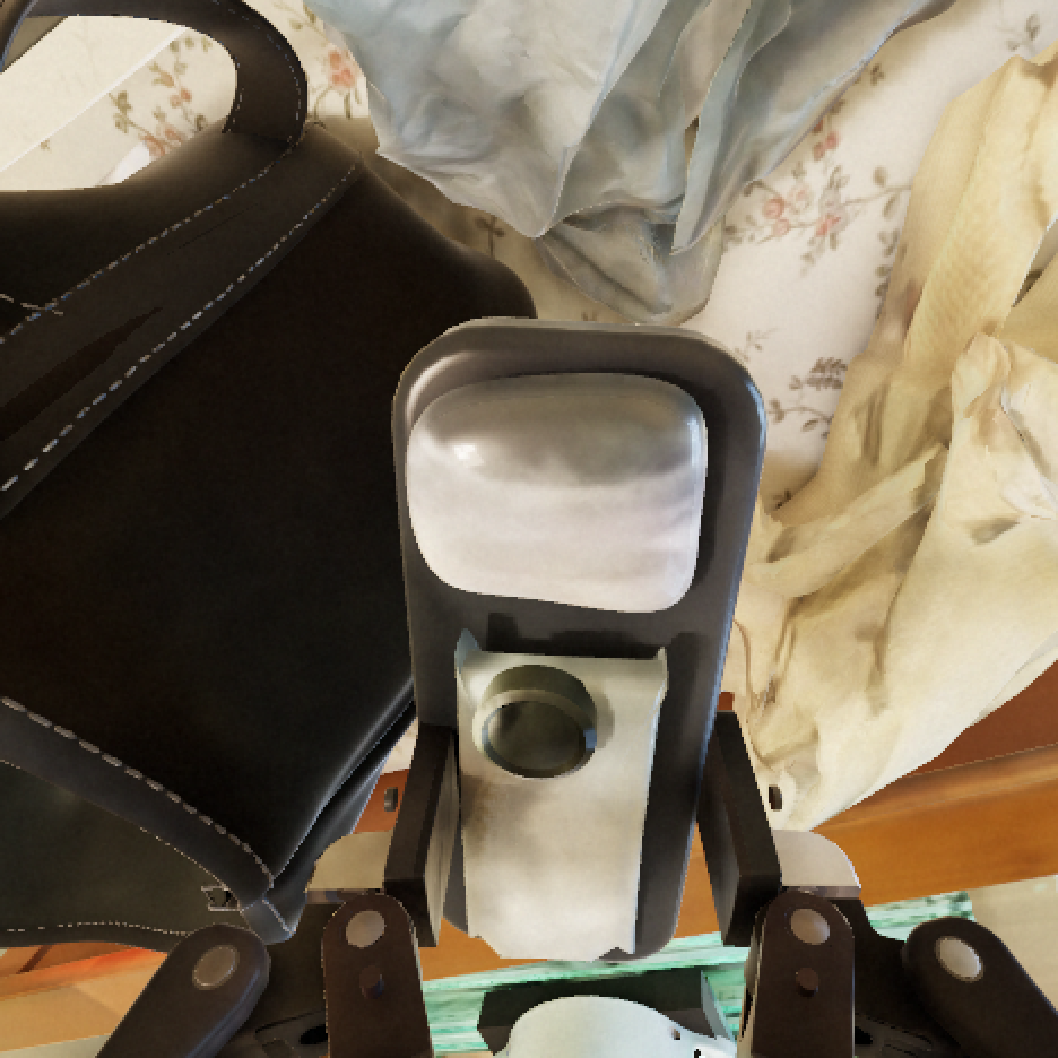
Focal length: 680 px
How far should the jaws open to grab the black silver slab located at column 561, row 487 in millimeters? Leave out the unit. 55
